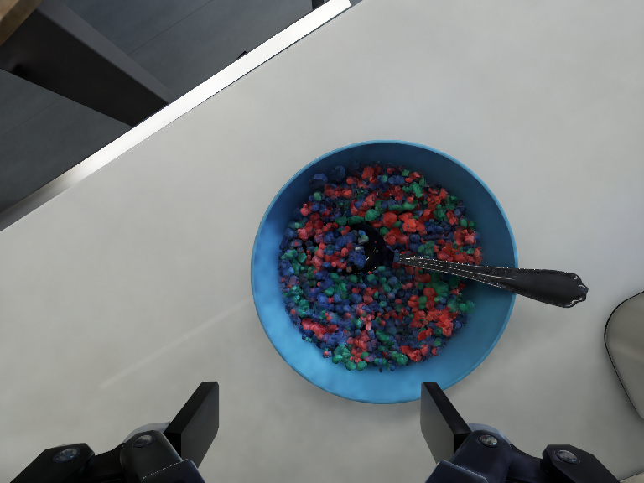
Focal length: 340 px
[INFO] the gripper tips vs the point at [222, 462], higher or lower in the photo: higher
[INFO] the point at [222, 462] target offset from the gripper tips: 87 mm to the left, then 133 mm down, then 142 mm forward
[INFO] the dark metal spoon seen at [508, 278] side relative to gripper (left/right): right
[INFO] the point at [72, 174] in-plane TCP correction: 253 mm to the left, then 132 mm up
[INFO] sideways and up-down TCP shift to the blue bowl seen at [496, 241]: 121 mm to the right, then 67 mm up
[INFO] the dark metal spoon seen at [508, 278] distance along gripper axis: 63 mm
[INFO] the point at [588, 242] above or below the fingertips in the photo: above
